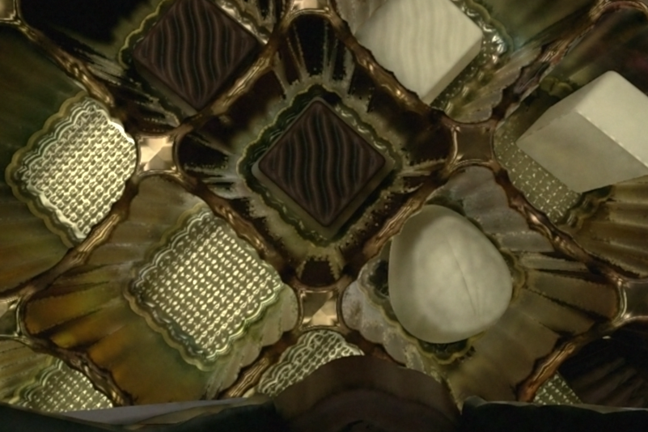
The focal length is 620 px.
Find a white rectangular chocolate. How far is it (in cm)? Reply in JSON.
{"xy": [601, 153], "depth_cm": 14.0}
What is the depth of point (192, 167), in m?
0.125
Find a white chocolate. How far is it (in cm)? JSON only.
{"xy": [443, 302], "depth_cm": 14.1}
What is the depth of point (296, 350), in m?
0.162
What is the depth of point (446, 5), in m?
0.151
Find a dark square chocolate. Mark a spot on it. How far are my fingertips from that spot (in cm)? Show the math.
Where the fingertips would meet: at (363, 391), depth ≈ 8.3 cm
Dark square chocolate: at (317, 172), depth ≈ 14.9 cm
Forward = object depth - fingertip depth = 14.9 - 8.3 = 6.6 cm
Right of the fingertips ≈ -0.7 cm
Down from the fingertips ≈ -3.0 cm
Distance = sqrt(forward^2 + right^2 + down^2) = sqrt(6.6^2 + (-0.7)^2 + (-3.0)^2) = 7.3 cm
